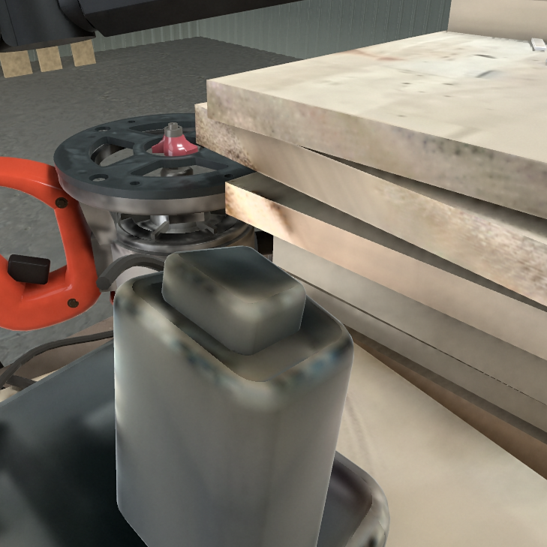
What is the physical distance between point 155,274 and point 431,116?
0.16 metres

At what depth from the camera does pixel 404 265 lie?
0.25 m

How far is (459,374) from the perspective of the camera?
0.26 metres

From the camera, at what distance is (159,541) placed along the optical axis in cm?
10.9

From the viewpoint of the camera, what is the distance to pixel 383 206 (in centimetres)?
23.1

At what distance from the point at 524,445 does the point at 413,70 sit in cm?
18.0

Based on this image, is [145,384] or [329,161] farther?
[329,161]

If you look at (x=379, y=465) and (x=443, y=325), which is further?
(x=443, y=325)

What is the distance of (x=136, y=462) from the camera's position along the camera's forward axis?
0.352 ft

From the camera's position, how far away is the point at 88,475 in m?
0.14

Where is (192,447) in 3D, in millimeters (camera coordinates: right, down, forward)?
(-12, 26, 92)

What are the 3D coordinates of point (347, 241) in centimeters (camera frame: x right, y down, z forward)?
(3.2, -1.4, 26.2)

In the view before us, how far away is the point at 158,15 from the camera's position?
69.3cm

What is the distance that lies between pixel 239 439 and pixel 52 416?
3.48 inches

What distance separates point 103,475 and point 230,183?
0.618 ft

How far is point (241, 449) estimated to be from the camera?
0.276 feet

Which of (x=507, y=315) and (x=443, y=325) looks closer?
(x=507, y=315)
